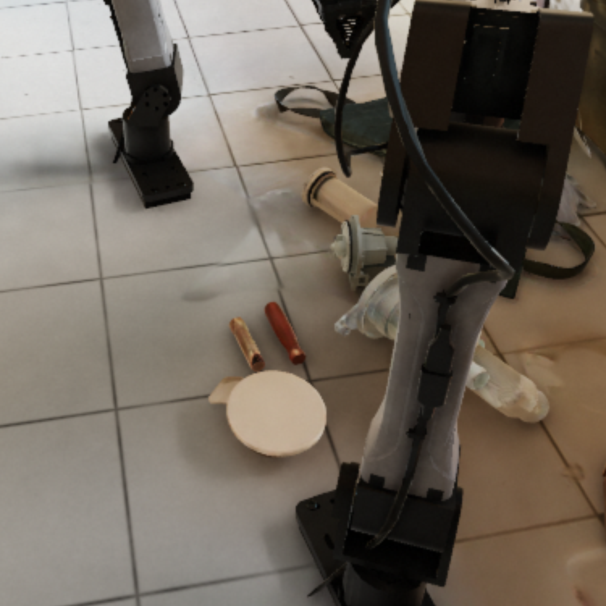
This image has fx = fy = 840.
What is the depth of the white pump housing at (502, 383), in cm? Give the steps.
Physical span ≈ 3.8 cm
Edges: (486, 401), (515, 371)
Apparent span = √((515 − 486)² + (401 − 371)²) = 42 px
Distance = focal length × physical span / apparent span = 840 × 3.8 / 42 = 76.0 cm
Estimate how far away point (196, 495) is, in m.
0.778
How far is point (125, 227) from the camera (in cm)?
107.7
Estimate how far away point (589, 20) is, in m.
0.427
